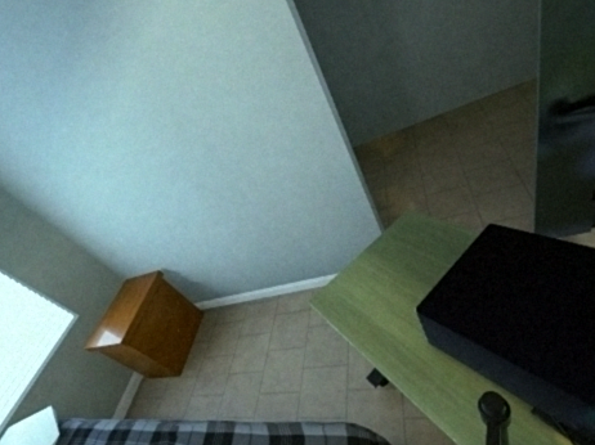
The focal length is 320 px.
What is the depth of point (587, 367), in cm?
62.0
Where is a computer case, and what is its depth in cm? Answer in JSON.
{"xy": [577, 344], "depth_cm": 65.2}
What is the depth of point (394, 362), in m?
1.007
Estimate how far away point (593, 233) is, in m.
1.755
